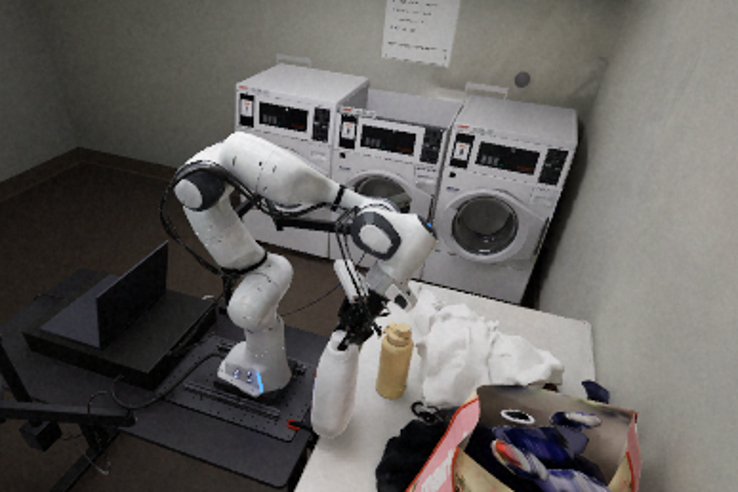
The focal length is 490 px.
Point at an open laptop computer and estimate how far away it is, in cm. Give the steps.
Position in the image: (117, 307)
Edge pixels: (68, 341), (167, 265)
Span in the image = √((167 − 68)² + (341 − 265)²) = 125 px
Real span ≈ 38.4 cm
Depth = focal length × real span / span in the image = 490 × 38.4 / 125 = 150.5 cm
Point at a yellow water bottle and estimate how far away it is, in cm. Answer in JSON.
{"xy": [389, 382], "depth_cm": 143.0}
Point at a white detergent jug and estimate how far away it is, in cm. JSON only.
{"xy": [338, 367], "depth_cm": 118.6}
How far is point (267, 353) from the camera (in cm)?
139.1
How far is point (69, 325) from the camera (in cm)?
158.4
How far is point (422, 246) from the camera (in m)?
1.021
